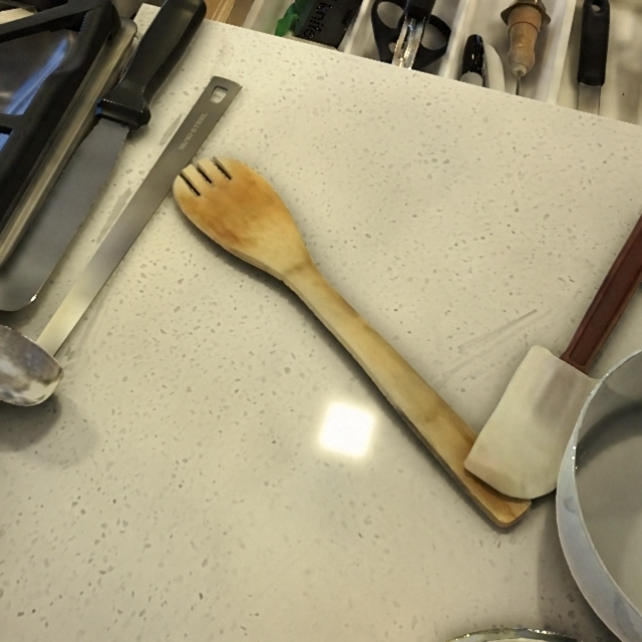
Q1. For the log: distance between the wooden utensil seen at (277,250) and the point at (170,503)?
1. 26.1 cm
2. 10.4 cm
3. 16.5 cm
4. 6.6 cm
A1. 3

Q2. How far is the point at (389,314) from where the picture was taken?
1. 37.8 cm
2. 25.8 cm
3. 17.7 cm
4. 55.4 cm
A2. 4

Q3. What is the distance between the camera and the wooden utensil seen at (277,250)?
1. 55.6 cm
2. 24.2 cm
3. 36.7 cm
4. 84.3 cm
A3. 1

Q4. Give me the range from the camera to the black handled knife seen at (138,78).
1. 34.3 cm
2. 61.2 cm
A4. 2

Q5. Which is nearest the camera out of the point at (613,35) and the metal scoop seen at (21,354)?
1. the metal scoop seen at (21,354)
2. the point at (613,35)
A5. 1

Q6. What distance separates the black handled knife seen at (138,78) from the metal scoop seen at (21,354)?
1. 23.4 cm
2. 48.4 cm
A6. 1

Q7. What depth would a depth sensor at the camera report for the point at (170,503)?
1. 48.5 cm
2. 73.8 cm
A7. 1

Q8. Which one is deeper in the image, the point at (530,545) or the point at (447,267)?
1. the point at (447,267)
2. the point at (530,545)
A8. 1

